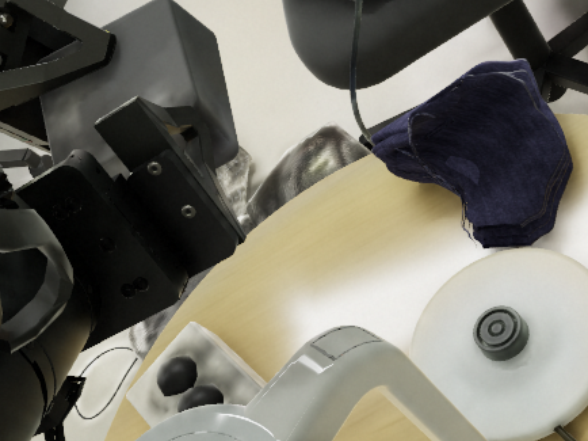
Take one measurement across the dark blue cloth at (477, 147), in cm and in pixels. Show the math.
Physical span ≈ 12.8 cm
Edge pixels: (439, 91), (538, 238)
Span in pixels = √((538 - 439)² + (238 - 91)²) = 177 px
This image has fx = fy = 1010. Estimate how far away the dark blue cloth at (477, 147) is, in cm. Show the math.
Depth = focal length · physical span / span in pixels = 1010 · 12.8 / 177 = 73.0 cm
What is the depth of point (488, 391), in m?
0.662
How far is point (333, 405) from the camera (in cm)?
44.8
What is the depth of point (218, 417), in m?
0.459
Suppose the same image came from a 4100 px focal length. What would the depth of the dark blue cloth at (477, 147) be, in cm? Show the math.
Depth = focal length · physical span / span in pixels = 4100 · 12.8 / 177 = 296.5 cm
